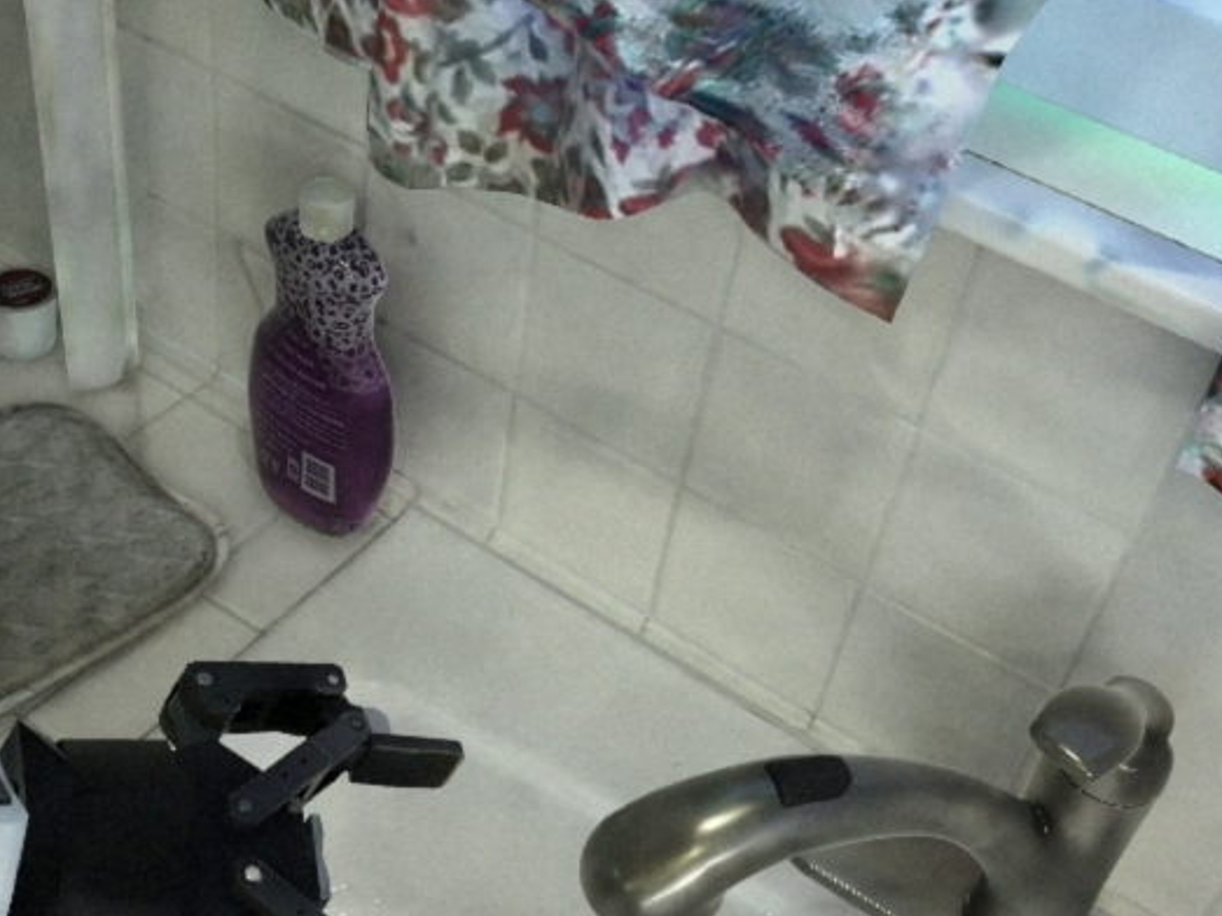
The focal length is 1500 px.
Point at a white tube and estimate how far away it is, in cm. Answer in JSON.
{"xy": [73, 45], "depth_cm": 80.6}
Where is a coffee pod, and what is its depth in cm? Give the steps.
Position in the image: (8, 293)
Edges: (17, 264), (17, 359)
Apparent size = 359 - 264 = 95 px
Actual size ≈ 6.1 cm
Distance from the camera = focal length · actual size / apparent size = 1500 · 6.1 / 95 = 96.3 cm
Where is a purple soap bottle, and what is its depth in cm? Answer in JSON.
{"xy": [339, 384], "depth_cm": 81.4}
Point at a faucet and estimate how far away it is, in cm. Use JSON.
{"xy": [622, 875], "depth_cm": 55.1}
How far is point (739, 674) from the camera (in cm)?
85.8
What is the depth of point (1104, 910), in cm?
78.7
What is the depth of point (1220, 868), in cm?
74.2
